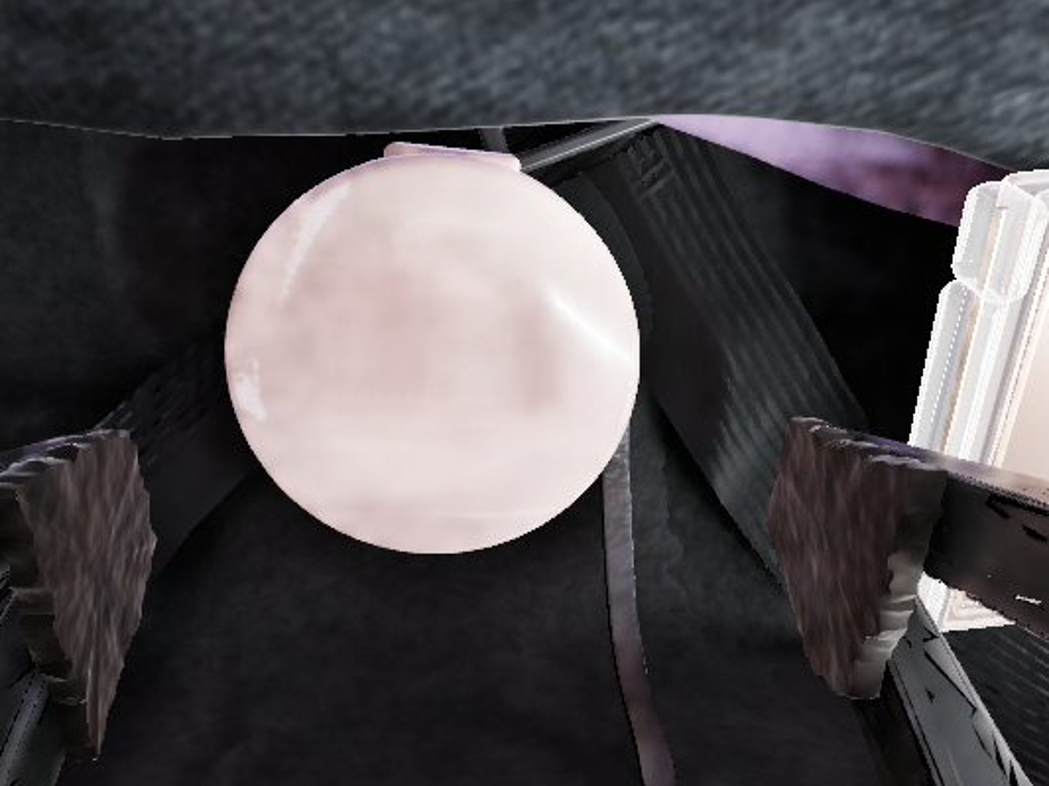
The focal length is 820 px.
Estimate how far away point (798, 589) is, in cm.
9.2
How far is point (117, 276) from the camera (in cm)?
12.4
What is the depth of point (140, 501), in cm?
9.3
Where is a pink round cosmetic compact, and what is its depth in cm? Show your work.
Position in the image: (467, 343)
Opposite edges: (287, 207), (577, 498)
Span in the image = √((577 - 287)² + (498 - 207)²) = 411 px
True span ≈ 5.7 cm
Depth = focal length · true span / span in the image = 820 · 5.7 / 411 = 11.4 cm
